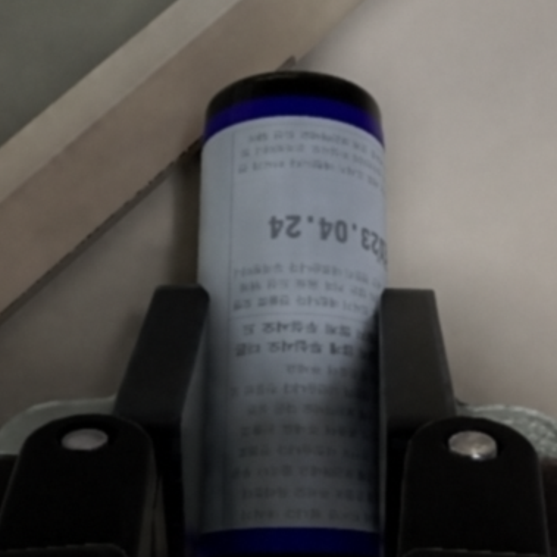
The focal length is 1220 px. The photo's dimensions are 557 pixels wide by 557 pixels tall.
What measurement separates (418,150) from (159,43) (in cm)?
4.5

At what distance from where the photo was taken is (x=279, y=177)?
0.479 feet

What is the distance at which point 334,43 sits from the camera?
191 mm

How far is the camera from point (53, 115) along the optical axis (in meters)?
0.16

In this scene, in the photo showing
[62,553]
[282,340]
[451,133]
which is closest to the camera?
[62,553]

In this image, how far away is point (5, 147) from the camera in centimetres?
15.8

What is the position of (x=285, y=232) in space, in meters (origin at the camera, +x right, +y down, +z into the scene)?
(0.001, -0.005, 0.144)

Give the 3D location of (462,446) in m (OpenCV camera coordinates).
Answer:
(0.016, 0.015, 0.108)

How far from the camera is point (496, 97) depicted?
0.616 ft

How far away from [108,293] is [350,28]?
5.7 cm

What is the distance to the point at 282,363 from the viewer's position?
13.8cm

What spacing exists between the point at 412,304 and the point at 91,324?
0.176 feet

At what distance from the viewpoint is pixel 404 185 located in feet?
0.60

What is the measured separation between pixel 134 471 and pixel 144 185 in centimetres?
8.3

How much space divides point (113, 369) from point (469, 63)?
72mm

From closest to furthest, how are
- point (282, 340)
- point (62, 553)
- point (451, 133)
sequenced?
1. point (62, 553)
2. point (282, 340)
3. point (451, 133)

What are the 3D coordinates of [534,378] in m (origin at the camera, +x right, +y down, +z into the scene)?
(0.036, 0.014, 0.173)

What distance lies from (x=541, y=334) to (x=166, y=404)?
7.3 cm

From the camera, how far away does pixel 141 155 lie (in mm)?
174

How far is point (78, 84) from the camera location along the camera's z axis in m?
0.16

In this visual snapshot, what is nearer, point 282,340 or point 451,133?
point 282,340
